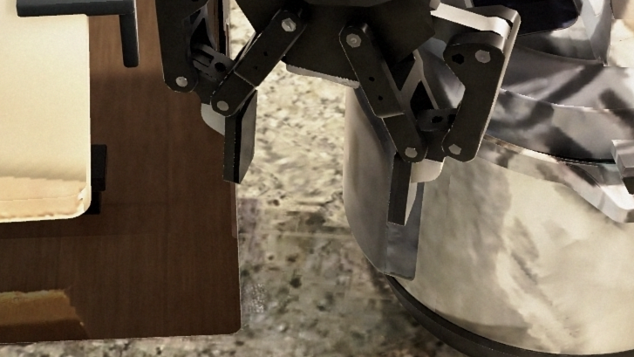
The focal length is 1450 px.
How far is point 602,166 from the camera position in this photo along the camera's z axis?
0.727m

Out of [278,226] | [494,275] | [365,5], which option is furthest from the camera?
[278,226]

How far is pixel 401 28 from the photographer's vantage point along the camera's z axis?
0.546 m

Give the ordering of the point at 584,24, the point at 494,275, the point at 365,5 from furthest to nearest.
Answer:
the point at 494,275, the point at 584,24, the point at 365,5

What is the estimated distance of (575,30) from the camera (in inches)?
29.03

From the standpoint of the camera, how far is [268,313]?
0.902 metres

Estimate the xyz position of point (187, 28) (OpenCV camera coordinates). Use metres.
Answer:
(-0.051, -0.059, 0.576)

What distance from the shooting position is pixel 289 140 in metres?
1.012

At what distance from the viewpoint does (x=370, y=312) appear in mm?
904

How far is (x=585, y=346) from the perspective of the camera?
0.827 meters

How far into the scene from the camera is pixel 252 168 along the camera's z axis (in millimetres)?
991

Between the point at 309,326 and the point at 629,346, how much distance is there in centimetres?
19.4

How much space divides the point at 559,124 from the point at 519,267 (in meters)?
0.101

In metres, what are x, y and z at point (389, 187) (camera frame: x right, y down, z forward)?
(0.040, 0.005, 0.800)

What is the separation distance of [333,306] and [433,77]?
21.3 cm

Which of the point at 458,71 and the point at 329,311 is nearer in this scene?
the point at 458,71

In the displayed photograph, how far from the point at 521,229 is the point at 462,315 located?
8.9 cm

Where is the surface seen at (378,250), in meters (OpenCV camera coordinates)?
(0.036, 0.042, 0.845)

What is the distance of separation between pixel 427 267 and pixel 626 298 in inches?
4.44

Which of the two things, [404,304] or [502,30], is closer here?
[502,30]

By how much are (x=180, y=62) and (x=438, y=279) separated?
0.970 ft

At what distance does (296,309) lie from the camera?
35.61 inches

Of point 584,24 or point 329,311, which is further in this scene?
point 329,311
